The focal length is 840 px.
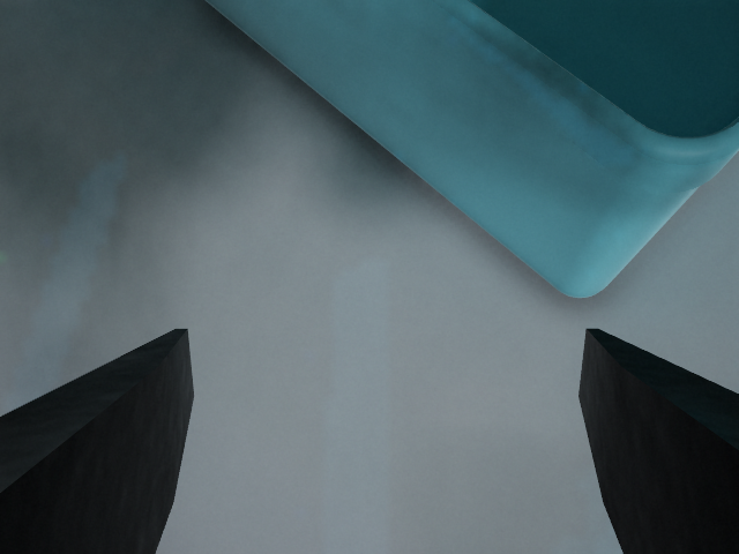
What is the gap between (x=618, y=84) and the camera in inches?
10.16

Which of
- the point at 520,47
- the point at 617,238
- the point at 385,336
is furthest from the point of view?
the point at 385,336

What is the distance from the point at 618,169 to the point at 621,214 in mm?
21

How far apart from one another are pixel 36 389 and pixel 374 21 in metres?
0.142

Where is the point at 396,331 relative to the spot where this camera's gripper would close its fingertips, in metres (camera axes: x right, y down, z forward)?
(0.006, 0.003, 0.128)

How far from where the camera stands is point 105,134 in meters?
0.268

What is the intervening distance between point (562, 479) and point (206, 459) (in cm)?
9.6

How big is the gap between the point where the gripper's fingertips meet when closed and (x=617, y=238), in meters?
0.088

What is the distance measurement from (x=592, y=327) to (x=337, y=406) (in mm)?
75

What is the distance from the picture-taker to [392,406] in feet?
0.754

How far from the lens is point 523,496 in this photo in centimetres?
21.9

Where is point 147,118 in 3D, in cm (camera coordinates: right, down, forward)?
(-7.1, -5.1, 26.9)

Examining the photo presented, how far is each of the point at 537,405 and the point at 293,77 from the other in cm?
12.9

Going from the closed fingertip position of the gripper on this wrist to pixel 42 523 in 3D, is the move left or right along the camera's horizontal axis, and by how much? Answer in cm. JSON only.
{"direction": "left", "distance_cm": 2.9}

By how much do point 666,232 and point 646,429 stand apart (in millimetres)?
168

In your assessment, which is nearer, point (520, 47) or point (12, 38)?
point (520, 47)

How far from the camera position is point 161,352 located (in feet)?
0.317

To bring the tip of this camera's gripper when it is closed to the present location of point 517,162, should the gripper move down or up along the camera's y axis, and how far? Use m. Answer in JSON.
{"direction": "up", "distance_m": 0.038}

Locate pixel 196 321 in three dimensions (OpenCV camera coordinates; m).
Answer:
(-0.050, 0.013, 0.243)

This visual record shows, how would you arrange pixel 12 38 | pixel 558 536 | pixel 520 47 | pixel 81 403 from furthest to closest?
pixel 12 38 > pixel 558 536 > pixel 520 47 > pixel 81 403

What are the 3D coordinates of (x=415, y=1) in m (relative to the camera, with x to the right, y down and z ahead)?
(0.008, -0.051, 0.155)

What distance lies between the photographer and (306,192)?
255 millimetres

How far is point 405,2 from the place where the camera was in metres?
0.159

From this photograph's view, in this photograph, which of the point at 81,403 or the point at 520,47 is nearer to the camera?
the point at 81,403

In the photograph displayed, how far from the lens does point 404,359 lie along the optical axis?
234 millimetres

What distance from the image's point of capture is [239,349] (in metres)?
0.239

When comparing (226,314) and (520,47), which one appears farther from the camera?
(226,314)
